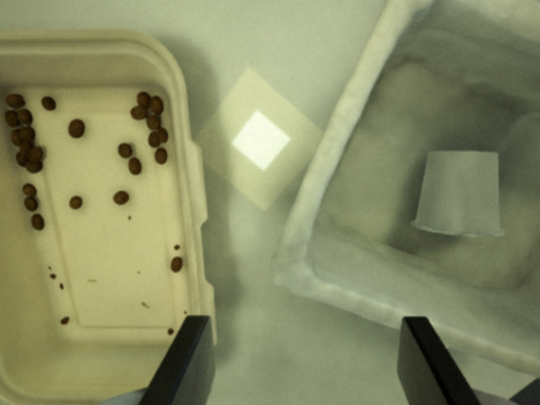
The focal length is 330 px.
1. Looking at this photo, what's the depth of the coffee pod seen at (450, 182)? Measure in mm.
170
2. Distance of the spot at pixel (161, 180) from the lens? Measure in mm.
236
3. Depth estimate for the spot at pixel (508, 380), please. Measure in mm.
249
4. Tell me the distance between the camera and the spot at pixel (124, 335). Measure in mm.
274
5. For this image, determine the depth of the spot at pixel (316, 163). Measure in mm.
134
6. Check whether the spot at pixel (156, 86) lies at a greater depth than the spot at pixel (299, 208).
yes
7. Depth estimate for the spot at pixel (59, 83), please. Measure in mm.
220
